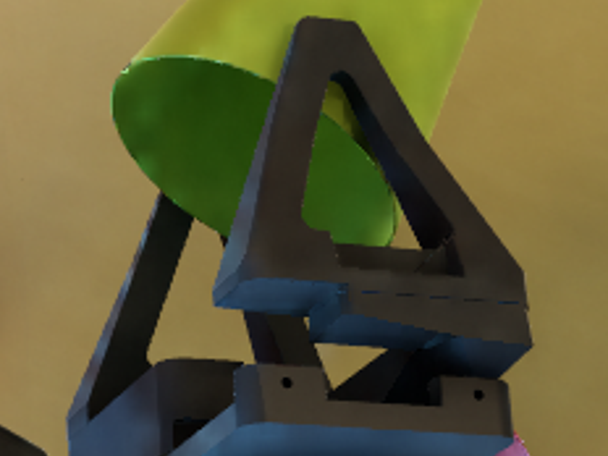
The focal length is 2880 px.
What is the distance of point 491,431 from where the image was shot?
0.625 m

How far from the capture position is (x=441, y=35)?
0.687 meters

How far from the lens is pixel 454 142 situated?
0.920m

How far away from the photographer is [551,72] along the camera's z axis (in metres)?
0.923

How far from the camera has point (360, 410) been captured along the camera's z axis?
0.614 m

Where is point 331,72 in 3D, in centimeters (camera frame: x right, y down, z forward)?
(0.6, -3.5, 65.1)

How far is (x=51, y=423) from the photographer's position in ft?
2.982

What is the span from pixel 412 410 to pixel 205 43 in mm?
102

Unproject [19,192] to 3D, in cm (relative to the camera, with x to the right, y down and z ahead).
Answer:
(-9.1, -1.1, 92.4)

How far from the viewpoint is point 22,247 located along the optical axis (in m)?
0.920

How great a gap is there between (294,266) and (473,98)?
322 millimetres

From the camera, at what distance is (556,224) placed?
2.996ft

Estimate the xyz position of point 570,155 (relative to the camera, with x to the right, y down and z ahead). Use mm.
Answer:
(84, -23, 917)

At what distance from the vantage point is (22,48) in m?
0.933
